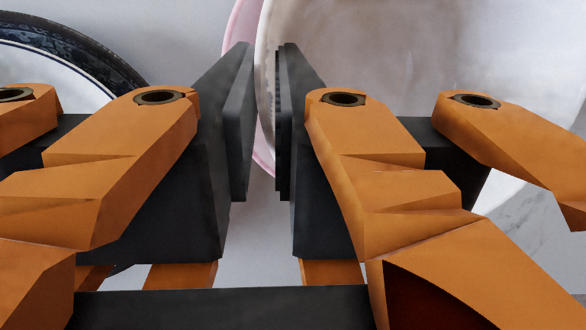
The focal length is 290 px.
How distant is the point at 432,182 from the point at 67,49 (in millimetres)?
237

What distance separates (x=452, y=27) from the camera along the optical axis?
0.432ft

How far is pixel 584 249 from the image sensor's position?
1.309 ft

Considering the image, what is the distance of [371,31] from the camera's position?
133 mm

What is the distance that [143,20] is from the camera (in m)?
0.21

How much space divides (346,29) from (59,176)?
5.21 inches

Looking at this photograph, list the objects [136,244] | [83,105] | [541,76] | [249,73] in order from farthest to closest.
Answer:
[83,105]
[541,76]
[249,73]
[136,244]

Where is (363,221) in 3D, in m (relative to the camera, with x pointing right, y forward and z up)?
(0.005, 0.020, -0.004)

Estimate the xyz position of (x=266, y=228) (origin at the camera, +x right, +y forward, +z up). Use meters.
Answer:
(-0.026, 0.282, -0.062)

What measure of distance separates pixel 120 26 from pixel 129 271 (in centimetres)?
21.0

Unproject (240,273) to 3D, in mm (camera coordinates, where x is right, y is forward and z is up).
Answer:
(-53, 293, -111)

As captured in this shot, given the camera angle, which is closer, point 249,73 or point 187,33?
point 249,73

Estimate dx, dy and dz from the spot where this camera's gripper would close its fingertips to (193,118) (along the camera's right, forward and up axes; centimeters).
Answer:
(-0.3, -6.8, -2.7)

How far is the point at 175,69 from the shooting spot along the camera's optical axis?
222mm

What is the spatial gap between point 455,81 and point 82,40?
218mm

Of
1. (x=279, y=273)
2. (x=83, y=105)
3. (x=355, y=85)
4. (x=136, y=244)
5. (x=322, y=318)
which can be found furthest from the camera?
(x=279, y=273)

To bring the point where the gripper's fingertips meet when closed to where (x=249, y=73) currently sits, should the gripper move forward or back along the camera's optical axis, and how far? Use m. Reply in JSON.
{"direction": "back", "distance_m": 0.036}

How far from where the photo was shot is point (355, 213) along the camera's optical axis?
0.071 feet

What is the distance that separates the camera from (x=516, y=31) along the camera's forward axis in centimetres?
11.3

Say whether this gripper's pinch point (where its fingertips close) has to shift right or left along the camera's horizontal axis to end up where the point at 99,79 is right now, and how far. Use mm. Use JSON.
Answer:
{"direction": "left", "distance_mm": 123}

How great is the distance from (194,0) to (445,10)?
0.558ft

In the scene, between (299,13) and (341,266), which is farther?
(299,13)

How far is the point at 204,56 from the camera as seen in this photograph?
22.3 centimetres

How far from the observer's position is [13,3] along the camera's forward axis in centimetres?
19.0

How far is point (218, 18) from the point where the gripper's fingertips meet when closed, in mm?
144

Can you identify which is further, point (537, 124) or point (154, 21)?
point (154, 21)

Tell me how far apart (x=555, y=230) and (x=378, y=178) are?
0.49m
